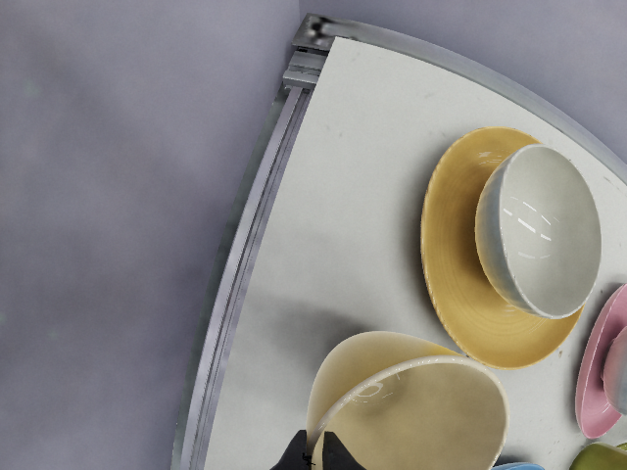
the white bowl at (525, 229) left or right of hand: right
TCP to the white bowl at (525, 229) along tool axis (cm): 11.5
